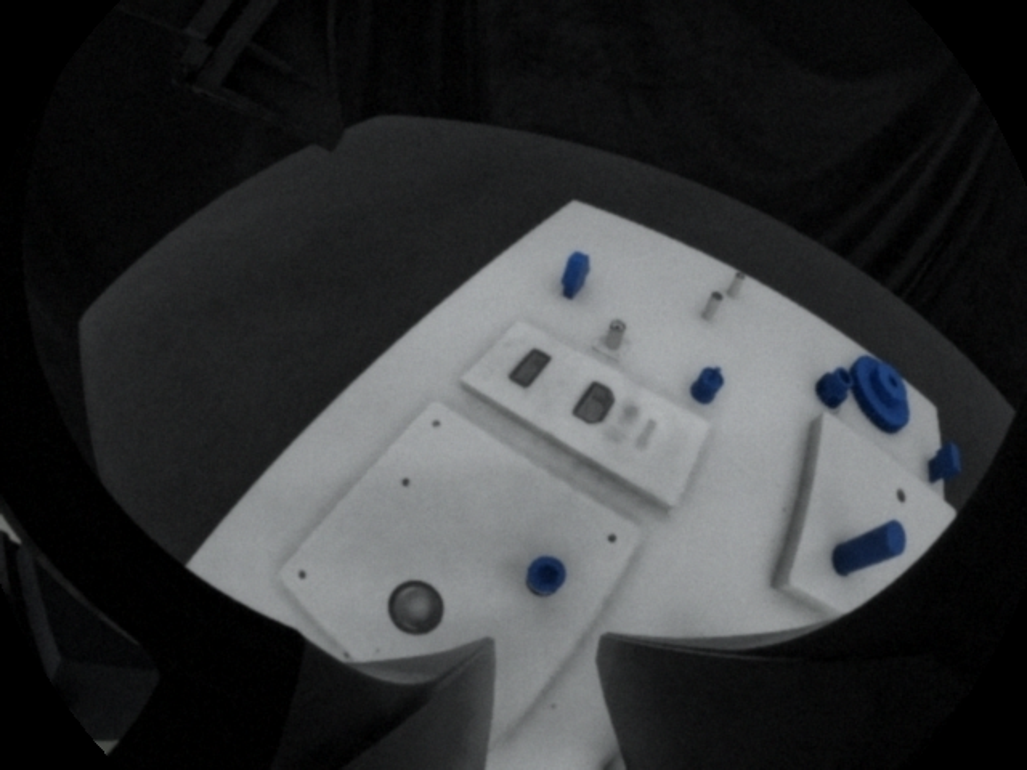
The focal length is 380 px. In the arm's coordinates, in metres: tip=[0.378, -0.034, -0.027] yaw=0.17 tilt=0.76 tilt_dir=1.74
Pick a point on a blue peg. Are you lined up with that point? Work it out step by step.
Blue peg: at (868, 543)
Going straight down, the gripper lands at: (537, 640)
Error right in the image ≈ 0.140 m
Error up in the image ≈ 0.011 m
Image right, in the arm's axes = (cos(yaw), sin(yaw)) = (cos(0.17), sin(0.17)) = (0.986, 0.169)
Image up, in the arm's axes = (-sin(yaw), cos(yaw)) = (-0.169, 0.986)
Move = error right × image right + error up × image up = 0.140 × (0.986, 0.169) + 0.011 × (-0.169, 0.986) = (0.136, 0.035) m
Target = tip + move = (0.378, -0.034) + (0.136, 0.035) = (0.514, 0.001) m
Length of the move = √(0.136² + 0.035²) = 0.140 m
Lined up (within 0.02 m)? 0.140 ≥ 0.02, so no
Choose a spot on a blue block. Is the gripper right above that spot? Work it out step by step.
Blue block: at (576, 281)
Going straight down, the gripper lands at: (537, 640)
Error right in the image ≈ 0.028 m
Error up in the image ≈ 0.182 m
Image right, in the arm's axes = (cos(yaw), sin(yaw)) = (cos(0.17), sin(0.17)) = (0.986, 0.169)
Image up, in the arm's axes = (-sin(yaw), cos(yaw)) = (-0.169, 0.986)
Move = error right × image right + error up × image up = 0.028 × (0.986, 0.169) + 0.182 × (-0.169, 0.986) = (-0.003, 0.184) m
Target = tip + move = (0.378, -0.034) + (-0.003, 0.184) = (0.375, 0.150) m
Length of the move = √((-0.003)² + 0.184²) = 0.184 m
Lined up (within 0.02 m)? 0.184 ≥ 0.02, so no
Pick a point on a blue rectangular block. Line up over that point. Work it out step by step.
Blue rectangular block: at (936, 462)
Going straight down, the gripper lands at: (537, 640)
Error right in the image ≈ 0.293 m
Error up in the image ≈ 0.046 m
Image right, in the arm's axes = (cos(yaw), sin(yaw)) = (cos(0.17), sin(0.17)) = (0.986, 0.169)
Image up, in the arm's axes = (-sin(yaw), cos(yaw)) = (-0.169, 0.986)
Move = error right × image right + error up × image up = 0.293 × (0.986, 0.169) + 0.046 × (-0.169, 0.986) = (0.281, 0.095) m
Target = tip + move = (0.378, -0.034) + (0.281, 0.095) = (0.659, 0.061) m
Length of the move = √(0.281² + 0.095²) = 0.297 m
Already lined up (within 0.02 m)? 0.297 ≥ 0.02, so no
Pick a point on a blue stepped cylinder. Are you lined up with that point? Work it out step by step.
Blue stepped cylinder: at (706, 377)
Going straight down, the gripper lands at: (537, 640)
Error right in the image ≈ 0.091 m
Error up in the image ≈ 0.114 m
Image right, in the arm's axes = (cos(yaw), sin(yaw)) = (cos(0.17), sin(0.17)) = (0.986, 0.169)
Image up, in the arm's axes = (-sin(yaw), cos(yaw)) = (-0.169, 0.986)
Move = error right × image right + error up × image up = 0.091 × (0.986, 0.169) + 0.114 × (-0.169, 0.986) = (0.070, 0.128) m
Target = tip + move = (0.378, -0.034) + (0.070, 0.128) = (0.448, 0.094) m
Length of the move = √(0.070² + 0.128²) = 0.146 m
Lined up (within 0.02 m)? 0.146 ≥ 0.02, so no
